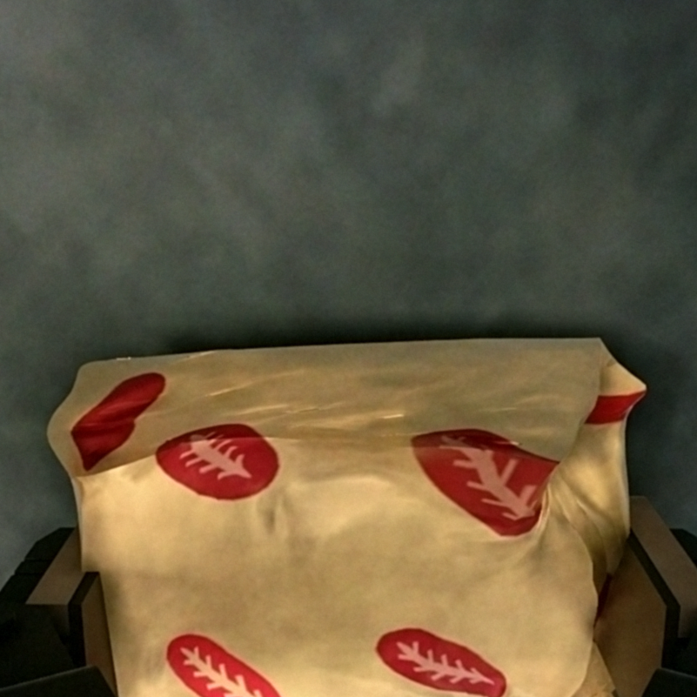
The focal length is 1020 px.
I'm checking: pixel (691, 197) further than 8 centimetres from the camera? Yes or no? yes
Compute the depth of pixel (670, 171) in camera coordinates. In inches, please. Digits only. 5
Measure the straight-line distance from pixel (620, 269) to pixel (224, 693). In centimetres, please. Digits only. 8
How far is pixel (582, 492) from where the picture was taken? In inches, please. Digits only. 5
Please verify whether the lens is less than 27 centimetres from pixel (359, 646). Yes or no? yes
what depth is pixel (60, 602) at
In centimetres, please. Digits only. 12
